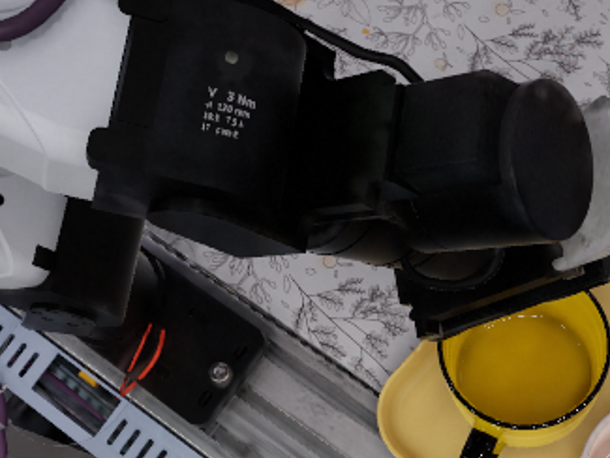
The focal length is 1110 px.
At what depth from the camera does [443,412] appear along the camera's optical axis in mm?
647

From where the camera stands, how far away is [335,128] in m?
0.399

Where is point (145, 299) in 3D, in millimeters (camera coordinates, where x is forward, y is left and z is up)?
(669, 96, -43)

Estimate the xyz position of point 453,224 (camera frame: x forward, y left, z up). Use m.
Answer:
(0.386, -0.052, 0.002)

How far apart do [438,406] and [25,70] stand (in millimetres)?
371

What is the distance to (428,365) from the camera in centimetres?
65.7

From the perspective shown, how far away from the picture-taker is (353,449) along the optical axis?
2.148ft

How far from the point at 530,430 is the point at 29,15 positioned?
0.337 meters

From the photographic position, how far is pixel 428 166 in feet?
1.203

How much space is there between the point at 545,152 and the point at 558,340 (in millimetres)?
289

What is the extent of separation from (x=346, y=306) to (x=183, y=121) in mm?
339

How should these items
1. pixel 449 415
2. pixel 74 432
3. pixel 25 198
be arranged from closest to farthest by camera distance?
1. pixel 25 198
2. pixel 449 415
3. pixel 74 432

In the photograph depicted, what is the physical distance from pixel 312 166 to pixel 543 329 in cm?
29.2

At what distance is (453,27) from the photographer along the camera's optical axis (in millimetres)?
735

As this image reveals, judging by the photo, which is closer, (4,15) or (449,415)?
(4,15)

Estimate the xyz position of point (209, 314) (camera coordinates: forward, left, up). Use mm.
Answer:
(683, 59, -53)

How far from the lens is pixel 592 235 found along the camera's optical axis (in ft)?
1.487

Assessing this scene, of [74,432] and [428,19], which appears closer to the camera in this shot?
[74,432]

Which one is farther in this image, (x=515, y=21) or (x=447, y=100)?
(x=515, y=21)

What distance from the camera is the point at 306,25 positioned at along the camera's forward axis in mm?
403

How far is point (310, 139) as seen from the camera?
1.332ft

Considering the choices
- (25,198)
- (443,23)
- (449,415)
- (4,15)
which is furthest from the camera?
(443,23)

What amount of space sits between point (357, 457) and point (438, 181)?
0.318 meters
